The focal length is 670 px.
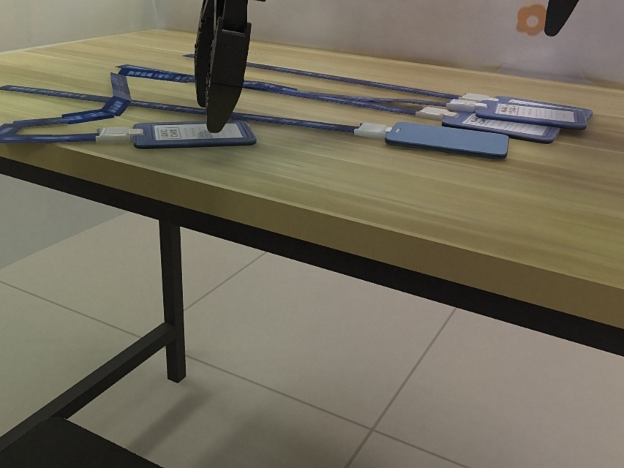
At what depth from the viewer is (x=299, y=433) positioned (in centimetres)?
133.5

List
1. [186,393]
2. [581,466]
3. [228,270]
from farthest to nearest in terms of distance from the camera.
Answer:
[228,270]
[186,393]
[581,466]

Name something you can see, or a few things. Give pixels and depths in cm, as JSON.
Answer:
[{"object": "blue badge holder", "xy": [241, 130], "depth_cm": 62.9}, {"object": "blue lanyard", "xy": [270, 118], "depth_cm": 67.8}]

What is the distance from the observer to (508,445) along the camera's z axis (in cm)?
133.6

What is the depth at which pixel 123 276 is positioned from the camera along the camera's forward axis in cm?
187.6

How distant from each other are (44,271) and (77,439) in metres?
1.106

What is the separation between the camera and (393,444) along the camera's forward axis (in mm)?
1320

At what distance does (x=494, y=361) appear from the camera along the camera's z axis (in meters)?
1.593

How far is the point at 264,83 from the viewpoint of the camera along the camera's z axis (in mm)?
806

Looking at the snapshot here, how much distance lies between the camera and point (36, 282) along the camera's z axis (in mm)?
1819

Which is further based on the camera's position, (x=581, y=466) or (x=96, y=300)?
(x=96, y=300)

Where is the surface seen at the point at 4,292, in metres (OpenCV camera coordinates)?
(-0.821, 0.157, 1.762)

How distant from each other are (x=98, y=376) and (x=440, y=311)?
92.8 centimetres

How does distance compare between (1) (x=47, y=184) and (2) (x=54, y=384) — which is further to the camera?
(2) (x=54, y=384)

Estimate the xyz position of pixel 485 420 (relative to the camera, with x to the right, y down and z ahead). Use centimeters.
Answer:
(36.0, 38.7, 140.1)

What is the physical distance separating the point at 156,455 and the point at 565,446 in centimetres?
80.2

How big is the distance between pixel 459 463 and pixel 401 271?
0.917 metres

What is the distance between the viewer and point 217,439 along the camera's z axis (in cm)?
130.7
